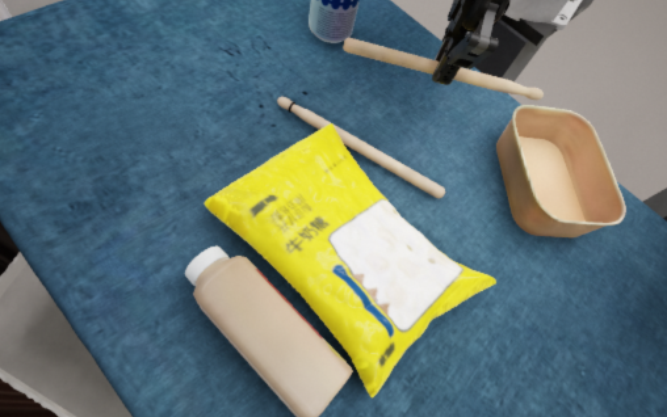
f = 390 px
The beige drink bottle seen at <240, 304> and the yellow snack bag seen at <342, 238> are 4.3 inches apart.
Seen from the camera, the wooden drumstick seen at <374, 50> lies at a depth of 16.7 inches.
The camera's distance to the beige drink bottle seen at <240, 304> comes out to 12.6 inches.
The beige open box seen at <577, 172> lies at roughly 19.9 inches from the camera.
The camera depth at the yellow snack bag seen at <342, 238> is 14.5 inches.
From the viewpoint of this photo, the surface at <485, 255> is 17.5 inches away.
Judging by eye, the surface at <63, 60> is 18.7 inches from the camera.
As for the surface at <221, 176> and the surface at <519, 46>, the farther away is the surface at <519, 46>.
